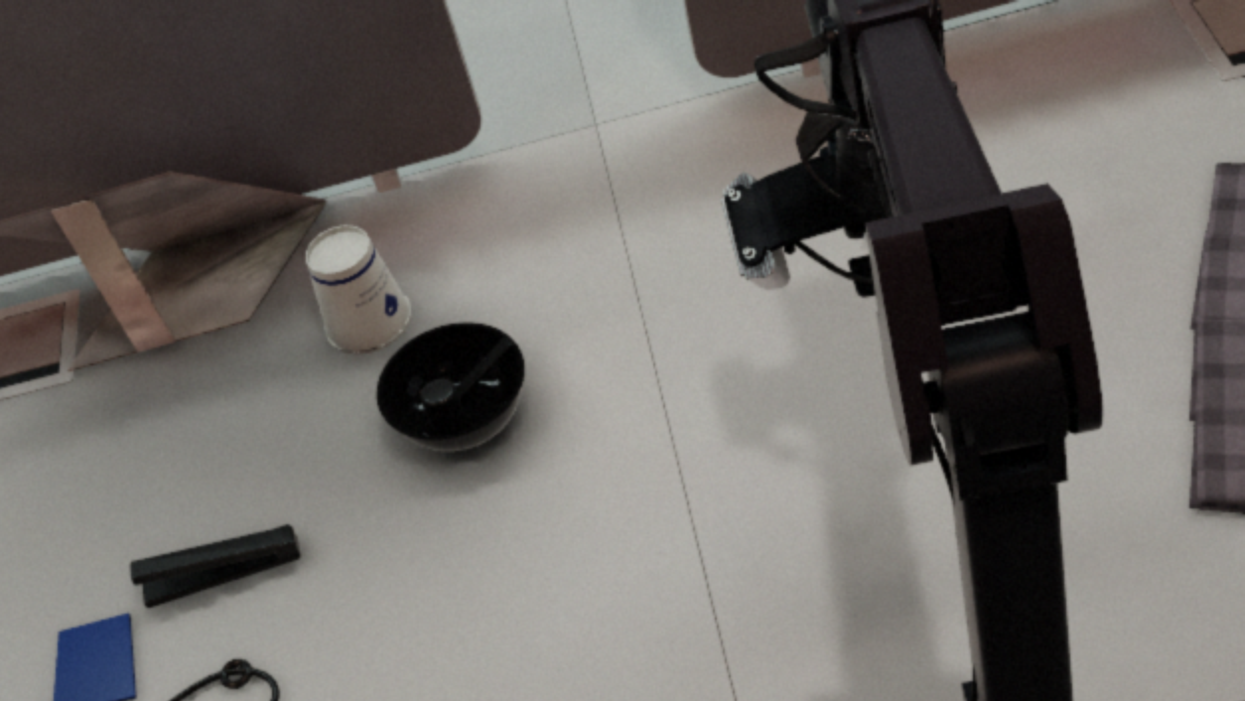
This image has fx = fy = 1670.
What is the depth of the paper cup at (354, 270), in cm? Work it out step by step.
True span ≈ 10.8 cm
Edge pixels: (342, 226), (376, 351)
Span in pixels = √((376 - 342)² + (351 - 226)²) = 130 px
Depth = focal length · true span / span in pixels = 1670 · 10.8 / 130 = 138.7 cm
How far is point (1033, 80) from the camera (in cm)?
142.5
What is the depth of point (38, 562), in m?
1.357
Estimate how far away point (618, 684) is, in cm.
115.1
